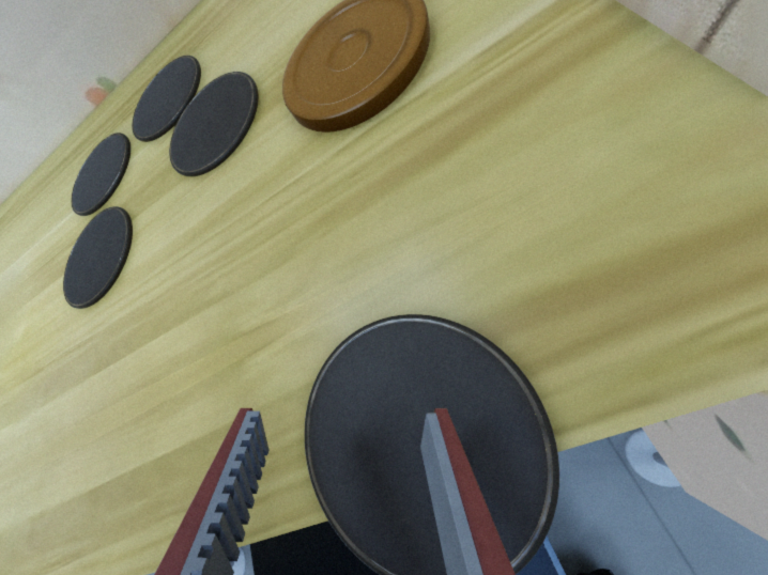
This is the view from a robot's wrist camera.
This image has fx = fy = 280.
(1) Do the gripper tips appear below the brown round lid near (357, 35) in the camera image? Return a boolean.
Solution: true
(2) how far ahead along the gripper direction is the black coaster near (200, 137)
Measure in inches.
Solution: 9
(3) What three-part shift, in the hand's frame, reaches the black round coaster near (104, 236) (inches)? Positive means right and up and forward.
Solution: (-10, 0, 9)
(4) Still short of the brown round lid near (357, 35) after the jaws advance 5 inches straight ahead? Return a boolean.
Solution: true
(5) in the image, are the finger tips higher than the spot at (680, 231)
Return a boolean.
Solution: false
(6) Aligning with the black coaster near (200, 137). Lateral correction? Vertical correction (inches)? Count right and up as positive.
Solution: (-6, 4)
